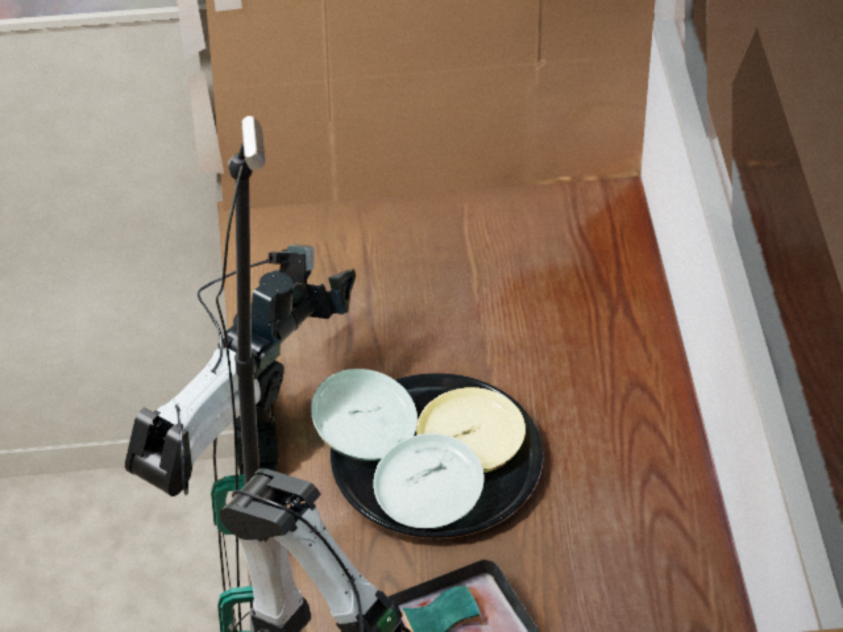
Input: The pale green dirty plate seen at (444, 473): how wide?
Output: The pale green dirty plate seen at (444, 473) is approximately 0.18 meters in width.
